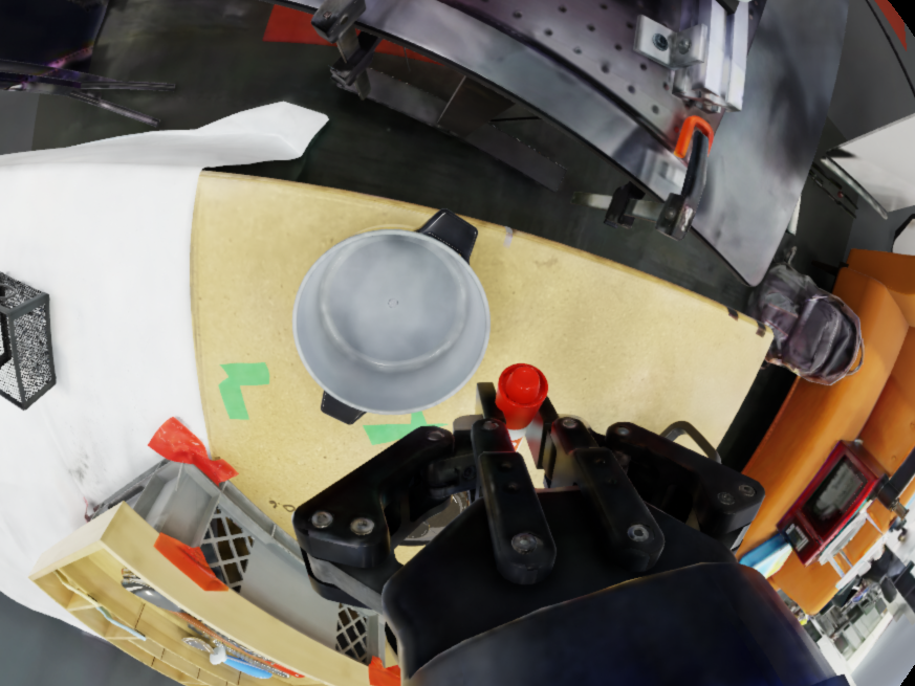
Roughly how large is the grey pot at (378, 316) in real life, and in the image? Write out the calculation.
Actual size ~ 12.5 cm
Edges: (295, 344), (486, 295)
Size in pixels = sqrt((486 - 295)**2 + (344 - 295)**2) = 197 px
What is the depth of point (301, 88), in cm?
78.0
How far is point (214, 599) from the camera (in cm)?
24.4
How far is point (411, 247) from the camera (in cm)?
27.4
